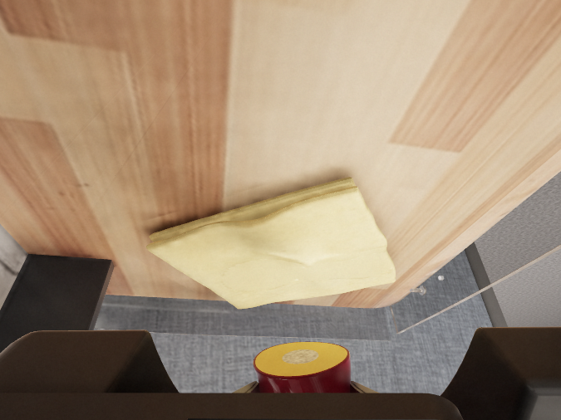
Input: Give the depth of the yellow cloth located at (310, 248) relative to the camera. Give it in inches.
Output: Approx. 6.6 in.
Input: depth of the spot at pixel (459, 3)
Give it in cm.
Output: Approx. 8.7 cm.
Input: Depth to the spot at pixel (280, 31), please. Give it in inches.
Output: Approx. 3.6 in.
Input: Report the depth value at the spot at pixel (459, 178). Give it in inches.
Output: Approx. 5.6 in.
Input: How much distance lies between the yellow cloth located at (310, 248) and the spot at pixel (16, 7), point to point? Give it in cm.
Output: Approx. 13.7 cm.
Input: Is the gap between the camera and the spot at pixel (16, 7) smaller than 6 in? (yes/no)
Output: Yes.
